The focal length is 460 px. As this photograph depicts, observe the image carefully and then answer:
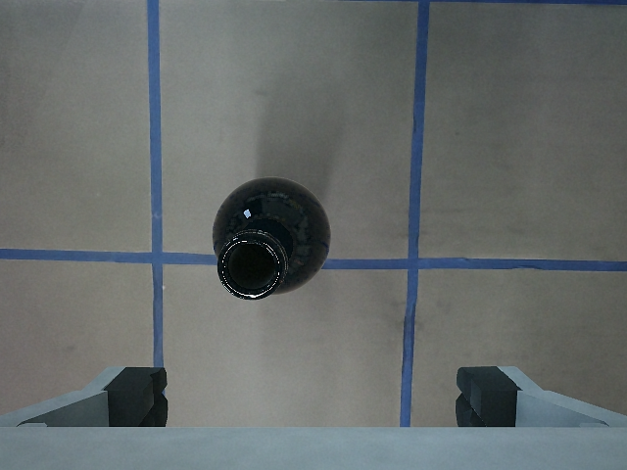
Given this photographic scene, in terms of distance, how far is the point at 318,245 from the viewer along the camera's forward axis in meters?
0.256

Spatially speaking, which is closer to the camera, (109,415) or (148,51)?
(109,415)

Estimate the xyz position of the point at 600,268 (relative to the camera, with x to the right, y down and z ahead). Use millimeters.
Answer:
(271, 32, 436)

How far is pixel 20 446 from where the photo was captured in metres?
0.066

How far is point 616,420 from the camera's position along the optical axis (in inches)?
3.55

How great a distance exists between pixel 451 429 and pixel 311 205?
193 mm

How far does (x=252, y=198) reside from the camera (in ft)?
0.817

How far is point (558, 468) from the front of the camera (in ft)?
0.203

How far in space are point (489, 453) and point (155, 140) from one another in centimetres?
40.8

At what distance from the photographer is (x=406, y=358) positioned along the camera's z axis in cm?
44.4

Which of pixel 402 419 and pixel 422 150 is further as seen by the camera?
pixel 402 419

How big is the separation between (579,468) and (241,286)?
137 mm

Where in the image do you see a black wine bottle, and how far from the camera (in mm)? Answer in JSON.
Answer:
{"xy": [272, 240], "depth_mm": 178}

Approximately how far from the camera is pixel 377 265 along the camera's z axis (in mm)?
433

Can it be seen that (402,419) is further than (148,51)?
Yes

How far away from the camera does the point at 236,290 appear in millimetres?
178

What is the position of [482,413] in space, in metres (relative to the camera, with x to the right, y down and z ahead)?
(0.039, 0.042, 0.107)

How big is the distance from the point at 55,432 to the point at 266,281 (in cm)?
12.0
